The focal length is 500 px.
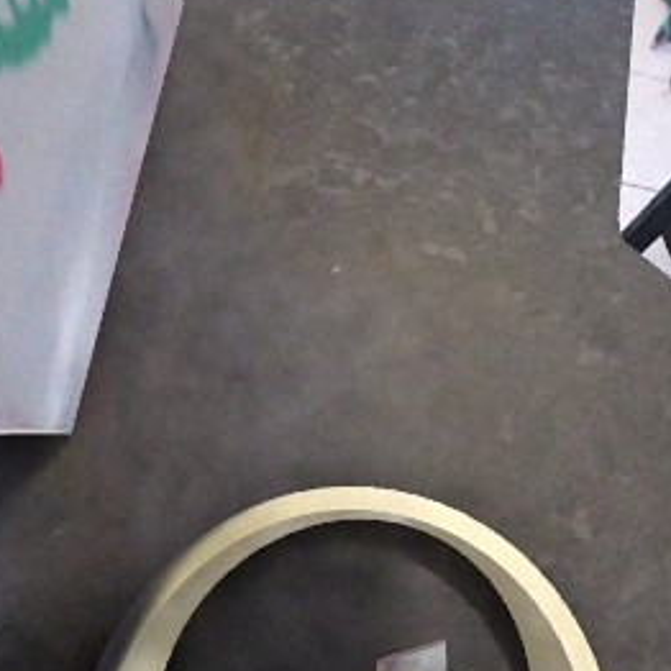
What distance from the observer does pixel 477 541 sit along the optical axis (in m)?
0.088

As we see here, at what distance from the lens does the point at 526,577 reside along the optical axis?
0.084 metres

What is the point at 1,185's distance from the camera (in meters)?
0.102

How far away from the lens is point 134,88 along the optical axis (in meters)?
0.147

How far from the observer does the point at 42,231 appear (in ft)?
0.371
